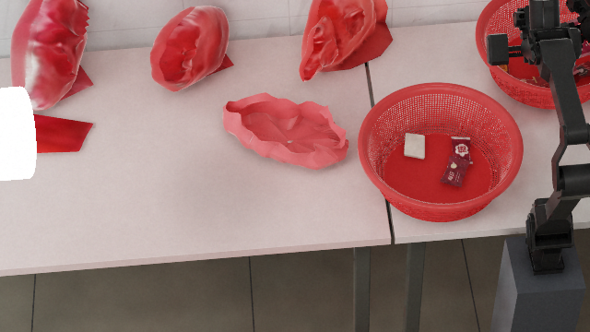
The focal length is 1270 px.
Input: What is the true 3D distance from the pinkish-red bag located at (253, 125) to the flat red packet located at (58, 128)?
Output: approx 0.44 metres
Input: Using depth, how far is the candy packet located at (462, 150) from the red plastic bag located at (336, 41)?
Output: Best guess: 0.39 metres.
Input: What's the depth to the red plastic bag located at (336, 41)?
Output: Depth: 2.91 metres.
Input: For this image, determine the depth of the candy packet located at (462, 150).
Output: The camera is 2.78 metres from the candy packet located at (462, 150).
Input: Where along the depth axis is the red mesh basket located at (495, 134), counting from the camera?
Output: The red mesh basket located at (495, 134) sits about 2.75 metres away.
Input: Depth of the surface at (312, 98) from the viewer?
Output: Approximately 2.92 metres.
